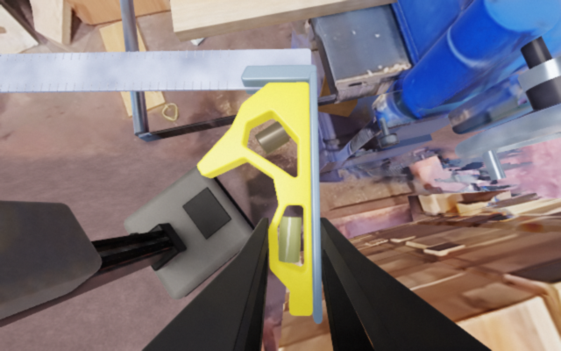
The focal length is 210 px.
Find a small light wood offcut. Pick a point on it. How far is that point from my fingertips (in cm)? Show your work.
Where the fingertips would meet: pixel (293, 226), depth ≈ 10.5 cm
Small light wood offcut: pixel (67, 27), depth ≈ 126.4 cm
Ahead = object depth - fingertip depth = 126.4 - 10.5 = 115.9 cm
Right of the fingertips ≈ -130.5 cm
Down from the fingertips ≈ -92.8 cm
Distance = √(ahead² + right² + down²) = √(115.9² + (-130.5)² + (-92.8)²) = 197.7 cm
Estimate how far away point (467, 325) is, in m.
0.164
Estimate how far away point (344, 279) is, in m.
0.065
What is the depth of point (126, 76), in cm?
12.1
